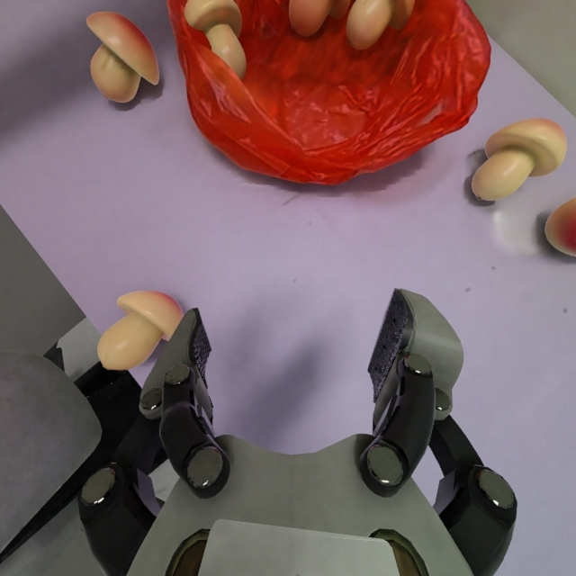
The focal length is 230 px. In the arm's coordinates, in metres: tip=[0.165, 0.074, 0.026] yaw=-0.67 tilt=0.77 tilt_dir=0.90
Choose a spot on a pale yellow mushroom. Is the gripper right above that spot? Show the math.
Pale yellow mushroom: pixel (154, 310)
Spot straight below the gripper: (291, 305)
Error right in the image ≈ -0.120 m
Error up in the image ≈ -0.003 m
Image right, in the arm's axes = (cos(yaw), sin(yaw)) = (cos(-0.67), sin(-0.67)) = (0.784, -0.621)
Image up, in the arm's axes = (-sin(yaw), cos(yaw)) = (0.621, 0.784)
Move = error right × image right + error up × image up = -0.120 × (0.784, -0.621) + (-0.003) × (0.621, 0.784) = (-0.096, 0.072) m
Target = tip + move = (0.165, 0.074) + (-0.096, 0.072) = (0.069, 0.146) m
Distance to move = √((-0.096)² + 0.072²) = 0.120 m
Lined up (within 0.02 m)? 0.120 ≥ 0.02, so no
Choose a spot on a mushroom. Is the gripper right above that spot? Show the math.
Mushroom: pixel (121, 64)
Spot straight below the gripper: (291, 305)
Error right in the image ≈ -0.177 m
Error up in the image ≈ 0.256 m
Image right, in the arm's axes = (cos(yaw), sin(yaw)) = (cos(-0.67), sin(-0.67)) = (0.784, -0.621)
Image up, in the arm's axes = (-sin(yaw), cos(yaw)) = (0.621, 0.784)
Move = error right × image right + error up × image up = -0.177 × (0.784, -0.621) + 0.256 × (0.621, 0.784) = (0.020, 0.311) m
Target = tip + move = (0.165, 0.074) + (0.020, 0.311) = (0.185, 0.385) m
Distance to move = √(0.020² + 0.311²) = 0.312 m
Lined up (within 0.02 m)? 0.312 ≥ 0.02, so no
